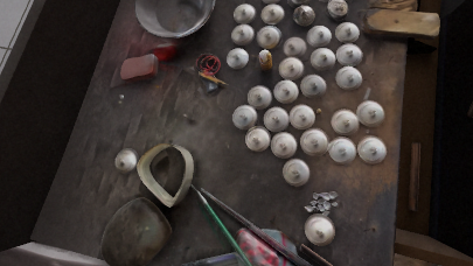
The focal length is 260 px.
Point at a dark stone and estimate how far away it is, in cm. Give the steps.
Pixel: (122, 242)
Endpoints: (113, 216), (154, 257)
Apparent size = sqrt((154 - 113)^2 + (257 - 216)^2) = 58 px
Real size: about 6.1 cm
Distance from the camera = focal length * real size / apparent size = 260 * 6.1 / 58 = 27.3 cm
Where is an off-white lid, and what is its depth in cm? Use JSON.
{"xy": [340, 125], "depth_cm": 28.4}
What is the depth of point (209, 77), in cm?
31.9
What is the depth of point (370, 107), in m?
0.283
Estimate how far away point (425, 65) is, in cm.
43.2
